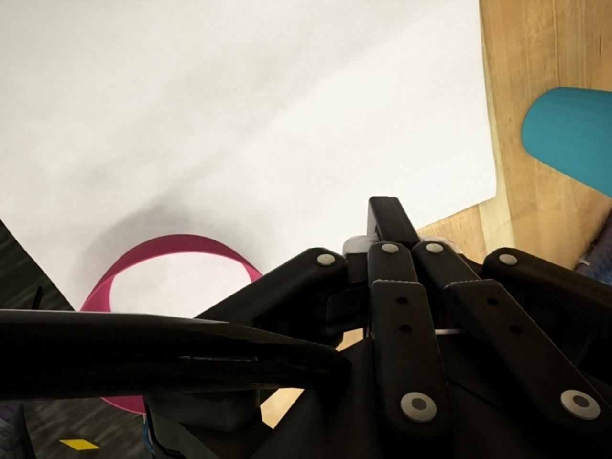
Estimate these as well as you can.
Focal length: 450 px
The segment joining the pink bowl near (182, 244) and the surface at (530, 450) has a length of 20.8 centimeters.
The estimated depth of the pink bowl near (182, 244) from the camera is 25.0 centimeters.
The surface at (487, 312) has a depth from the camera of 9.2 centimeters.
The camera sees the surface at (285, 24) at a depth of 25.0 centimeters.
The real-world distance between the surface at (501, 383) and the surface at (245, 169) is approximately 21.6 centimeters.
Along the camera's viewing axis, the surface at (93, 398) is 157.6 centimeters out.
